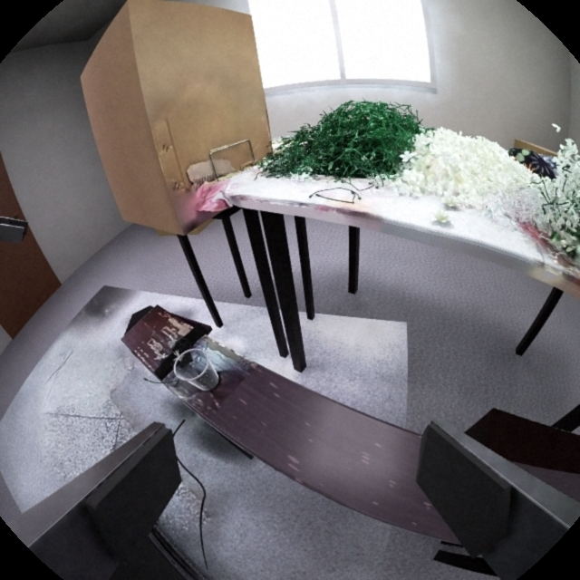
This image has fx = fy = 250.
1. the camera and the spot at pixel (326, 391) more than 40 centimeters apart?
Yes.
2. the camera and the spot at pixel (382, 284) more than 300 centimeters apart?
No.
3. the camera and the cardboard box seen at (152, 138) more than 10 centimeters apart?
Yes.
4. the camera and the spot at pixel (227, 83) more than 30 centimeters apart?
Yes.
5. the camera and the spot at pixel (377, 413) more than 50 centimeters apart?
Yes.
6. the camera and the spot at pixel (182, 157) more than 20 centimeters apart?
Yes.
